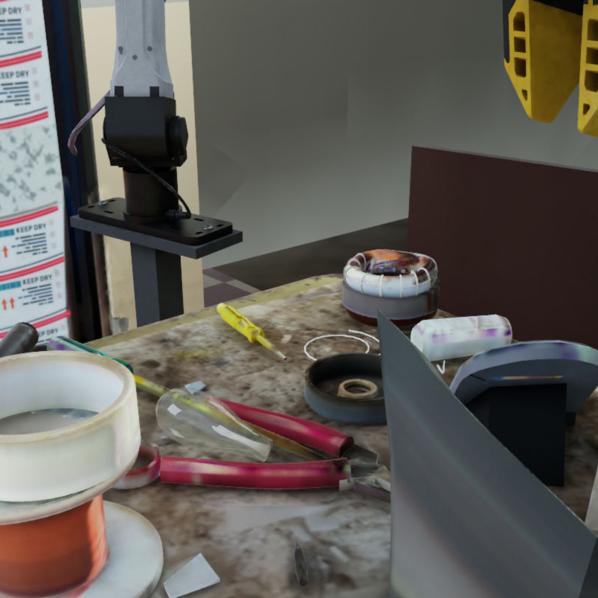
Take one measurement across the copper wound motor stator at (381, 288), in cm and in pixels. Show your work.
Actual span: about 8.5 cm
Endpoints: (342, 288), (439, 288)
Span in pixels = 439 - 342 = 97 px
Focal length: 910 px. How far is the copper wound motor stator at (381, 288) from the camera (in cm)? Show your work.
Depth = focal length * actual span / span in pixels = 910 * 8.5 / 97 = 79.7 cm
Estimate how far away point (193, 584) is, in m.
0.48
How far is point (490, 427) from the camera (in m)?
0.58
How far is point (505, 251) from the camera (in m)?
1.35
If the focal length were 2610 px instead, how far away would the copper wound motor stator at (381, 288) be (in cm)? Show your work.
Depth = focal length * actual span / span in pixels = 2610 * 8.5 / 97 = 228.7 cm
